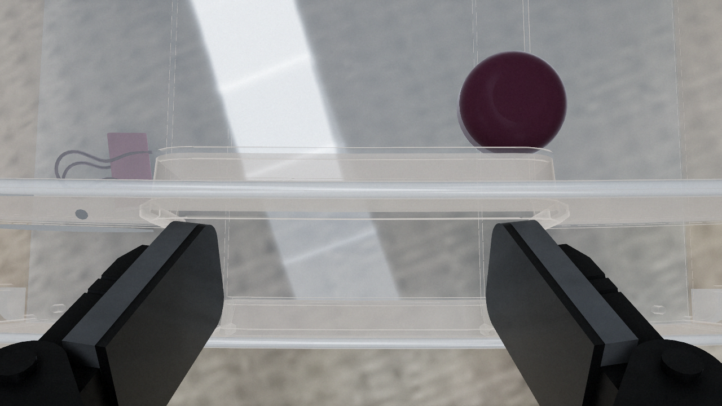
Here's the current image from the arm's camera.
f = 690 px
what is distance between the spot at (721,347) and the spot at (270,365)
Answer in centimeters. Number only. 13.7
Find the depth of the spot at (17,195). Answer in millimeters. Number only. 91
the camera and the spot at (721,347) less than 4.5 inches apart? no
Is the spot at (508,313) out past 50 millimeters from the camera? yes
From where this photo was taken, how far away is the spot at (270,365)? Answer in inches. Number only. 8.2
